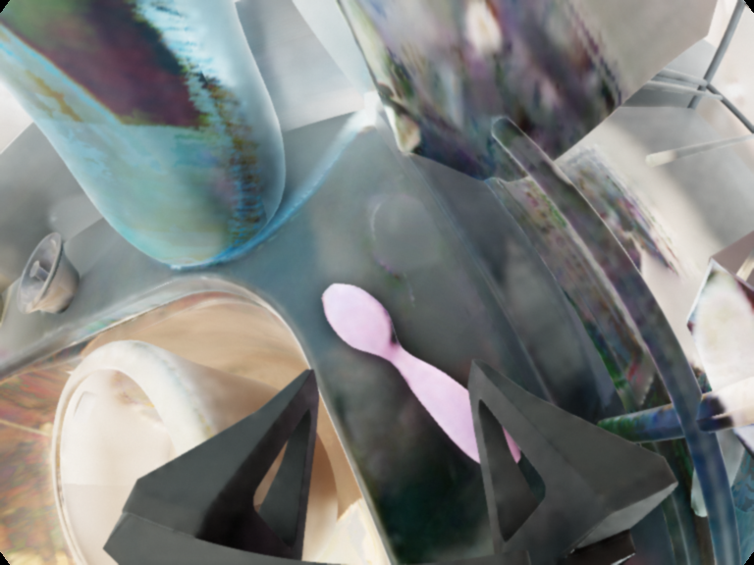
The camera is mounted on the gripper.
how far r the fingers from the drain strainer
28 cm
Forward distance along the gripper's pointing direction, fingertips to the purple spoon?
4 cm
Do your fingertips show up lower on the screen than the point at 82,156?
yes
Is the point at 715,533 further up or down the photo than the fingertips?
down
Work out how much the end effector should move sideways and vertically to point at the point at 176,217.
10 cm to the left, then 5 cm up
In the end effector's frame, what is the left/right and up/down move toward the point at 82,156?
12 cm to the left, then 9 cm up
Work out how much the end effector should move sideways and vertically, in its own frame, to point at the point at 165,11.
7 cm to the left, then 13 cm up
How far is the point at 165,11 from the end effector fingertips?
15 cm
